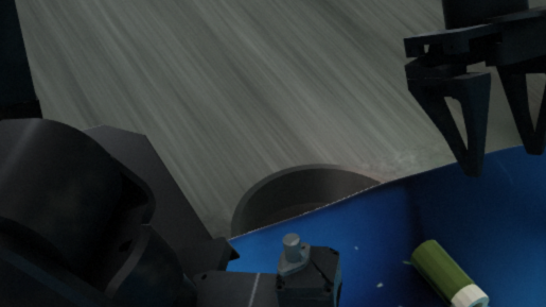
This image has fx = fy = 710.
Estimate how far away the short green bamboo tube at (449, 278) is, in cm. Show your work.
True size ≈ 2.6 cm
Opposite edges: (436, 292), (461, 268)
Size in pixels = √((461 − 436)² + (292 − 268)²) = 35 px
Distance from the camera = focal length × true size ÷ size in pixels = 710 × 2.6 ÷ 35 = 52.7 cm
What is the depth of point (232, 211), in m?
1.63
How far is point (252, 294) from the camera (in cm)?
32.2
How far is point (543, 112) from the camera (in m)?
0.51
